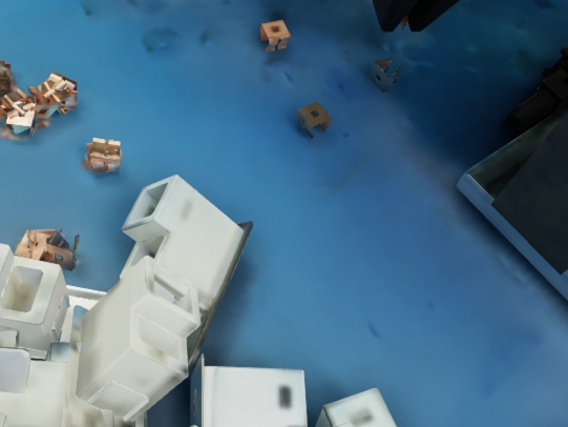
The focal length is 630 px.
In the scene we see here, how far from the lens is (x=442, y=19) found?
0.725 feet

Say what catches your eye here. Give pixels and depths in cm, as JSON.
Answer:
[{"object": "white housing", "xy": [159, 229], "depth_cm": 13.8}, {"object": "black plunger", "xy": [558, 96], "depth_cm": 19.5}]

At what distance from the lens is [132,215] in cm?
14.6

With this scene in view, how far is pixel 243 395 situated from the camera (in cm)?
13.0

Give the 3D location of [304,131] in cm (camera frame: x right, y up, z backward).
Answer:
(0.6, 2.4, -18.9)

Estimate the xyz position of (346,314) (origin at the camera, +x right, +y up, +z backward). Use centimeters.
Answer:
(1.6, -2.6, -16.1)

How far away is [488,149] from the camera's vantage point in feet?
0.64

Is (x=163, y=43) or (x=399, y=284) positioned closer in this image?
(x=399, y=284)

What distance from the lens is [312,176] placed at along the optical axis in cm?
18.1

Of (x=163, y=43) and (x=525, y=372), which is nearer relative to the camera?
(x=525, y=372)

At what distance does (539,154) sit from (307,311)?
0.07 m

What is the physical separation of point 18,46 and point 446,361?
15.4 cm

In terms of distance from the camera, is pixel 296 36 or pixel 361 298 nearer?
pixel 361 298

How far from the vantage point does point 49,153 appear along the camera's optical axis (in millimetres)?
173

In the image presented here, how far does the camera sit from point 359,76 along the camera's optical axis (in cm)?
20.3

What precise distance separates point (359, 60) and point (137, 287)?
0.380ft

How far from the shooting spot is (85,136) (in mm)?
178

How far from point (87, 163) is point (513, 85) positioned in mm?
137
